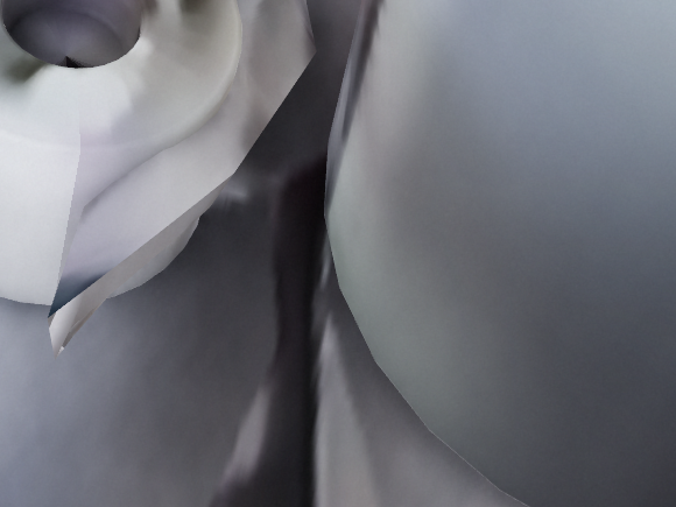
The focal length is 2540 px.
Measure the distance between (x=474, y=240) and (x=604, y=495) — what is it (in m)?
0.061

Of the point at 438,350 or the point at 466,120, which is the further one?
the point at 438,350

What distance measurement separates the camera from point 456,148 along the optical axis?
1.494ft

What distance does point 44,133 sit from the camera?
48.2cm

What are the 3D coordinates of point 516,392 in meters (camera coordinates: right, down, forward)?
(0.034, 0.026, 0.481)

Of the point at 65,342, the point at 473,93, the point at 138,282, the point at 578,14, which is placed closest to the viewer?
the point at 578,14

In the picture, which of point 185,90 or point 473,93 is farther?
point 185,90

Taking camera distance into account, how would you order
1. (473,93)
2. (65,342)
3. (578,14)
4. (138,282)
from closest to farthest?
(578,14) → (473,93) → (65,342) → (138,282)

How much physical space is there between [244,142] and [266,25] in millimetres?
32

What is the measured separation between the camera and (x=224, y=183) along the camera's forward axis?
0.494 metres

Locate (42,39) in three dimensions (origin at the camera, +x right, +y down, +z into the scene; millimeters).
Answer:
(-60, -43, 512)

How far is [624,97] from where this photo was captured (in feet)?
1.344

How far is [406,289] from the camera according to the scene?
494 mm

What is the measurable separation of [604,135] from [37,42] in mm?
141

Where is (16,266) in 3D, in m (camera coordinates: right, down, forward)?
(-0.065, 0.003, 0.512)

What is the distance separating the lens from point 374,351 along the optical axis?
1.696 feet

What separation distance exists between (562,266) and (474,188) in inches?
0.86

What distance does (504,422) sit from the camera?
49.1 centimetres

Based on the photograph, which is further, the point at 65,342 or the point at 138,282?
the point at 138,282

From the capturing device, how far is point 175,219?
486 mm

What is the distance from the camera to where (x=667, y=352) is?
448mm

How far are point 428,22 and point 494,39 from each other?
0.025m

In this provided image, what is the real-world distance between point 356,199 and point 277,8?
46 millimetres
